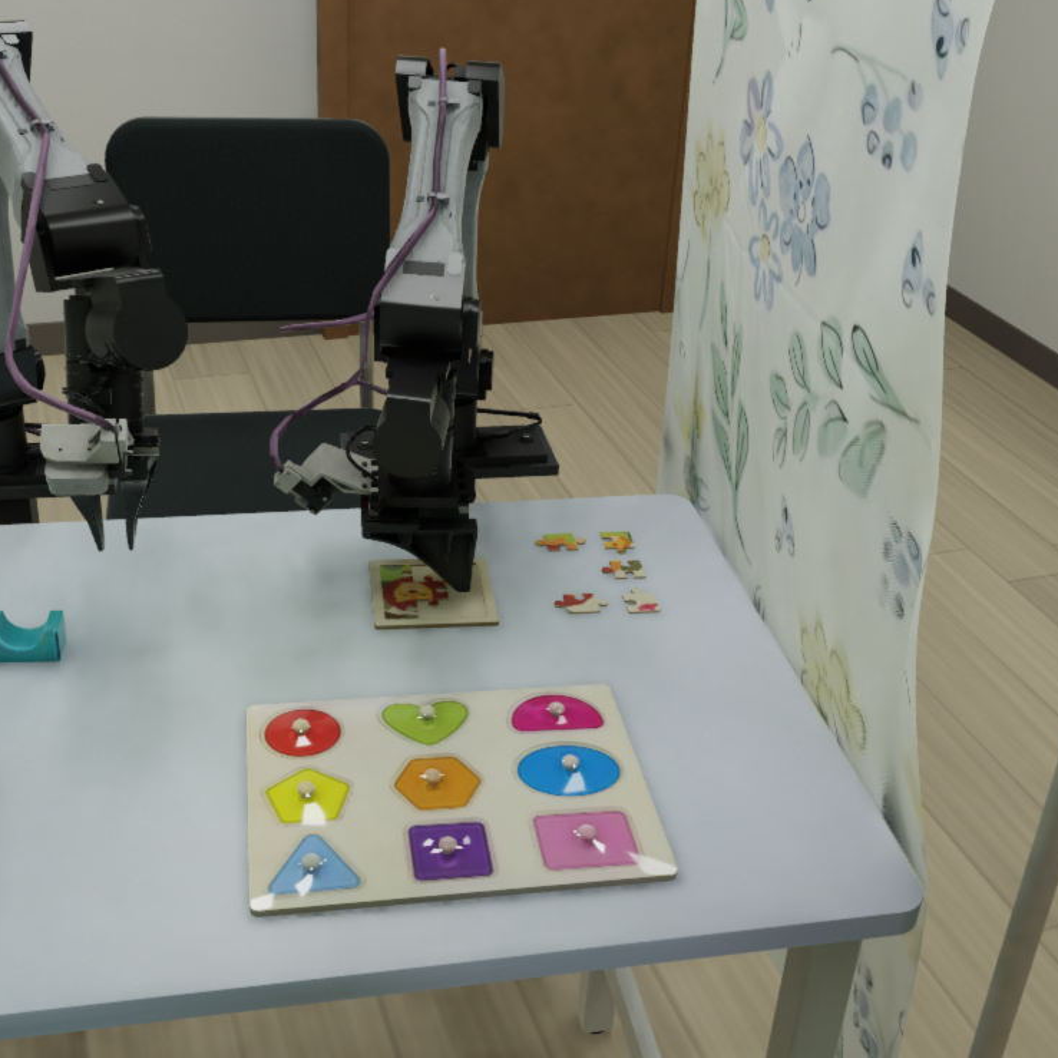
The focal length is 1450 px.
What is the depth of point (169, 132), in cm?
206.6
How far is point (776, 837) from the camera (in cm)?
106.7
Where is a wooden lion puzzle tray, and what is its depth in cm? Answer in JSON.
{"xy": [478, 611], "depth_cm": 129.9}
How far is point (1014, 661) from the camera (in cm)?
260.6
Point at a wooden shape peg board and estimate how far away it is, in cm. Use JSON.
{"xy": [519, 790], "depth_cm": 107.5}
